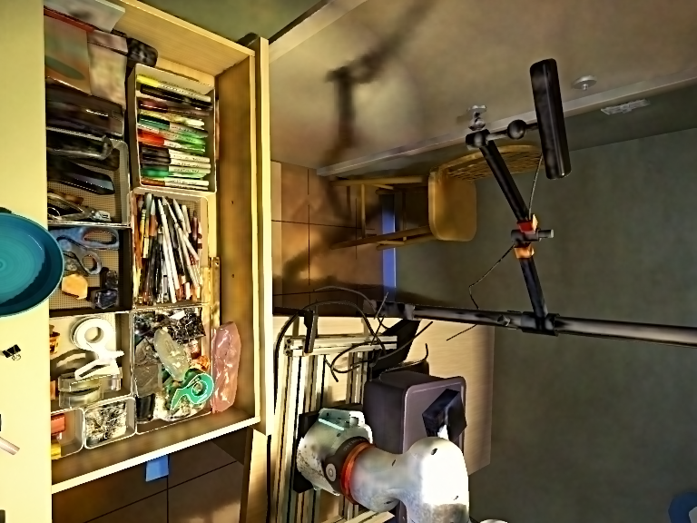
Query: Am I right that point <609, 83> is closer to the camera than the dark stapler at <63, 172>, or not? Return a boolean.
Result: False
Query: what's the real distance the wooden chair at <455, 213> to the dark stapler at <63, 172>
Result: Roughly 1497 mm
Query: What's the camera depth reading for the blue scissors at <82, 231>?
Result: Roughly 671 mm
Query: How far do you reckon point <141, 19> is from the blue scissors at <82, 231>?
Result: Roughly 383 mm
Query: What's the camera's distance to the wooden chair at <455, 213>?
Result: Roughly 1778 mm
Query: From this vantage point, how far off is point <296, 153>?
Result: Roughly 1755 mm
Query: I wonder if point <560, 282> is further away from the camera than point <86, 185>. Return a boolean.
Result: True
